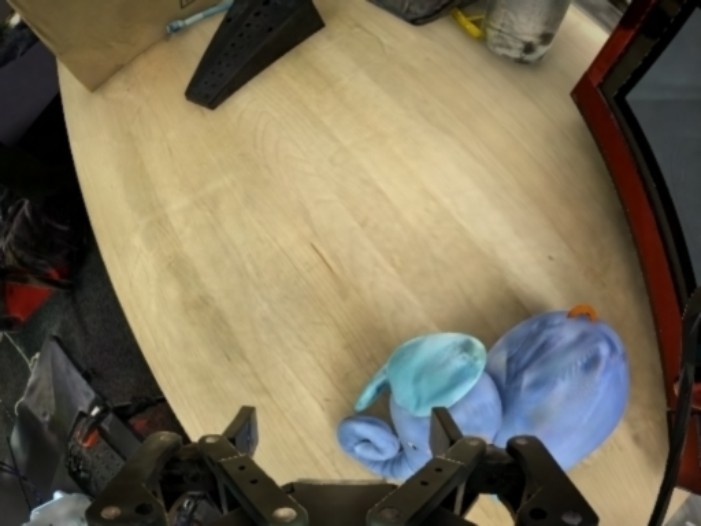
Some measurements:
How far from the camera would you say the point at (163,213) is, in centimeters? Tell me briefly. It's about 38.8 cm away.
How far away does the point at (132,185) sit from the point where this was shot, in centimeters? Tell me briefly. It's about 40.2 cm away.
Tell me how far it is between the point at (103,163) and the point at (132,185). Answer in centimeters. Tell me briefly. I'd say 8.1 cm.
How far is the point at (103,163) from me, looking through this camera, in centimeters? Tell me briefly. It's roughly 41.7 cm from the lens.
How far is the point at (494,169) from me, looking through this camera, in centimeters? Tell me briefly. Approximately 36.7 cm.
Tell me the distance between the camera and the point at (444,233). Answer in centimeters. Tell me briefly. Its depth is about 35.5 cm.
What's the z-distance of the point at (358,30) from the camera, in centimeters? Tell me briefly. Roughly 43.1 cm.
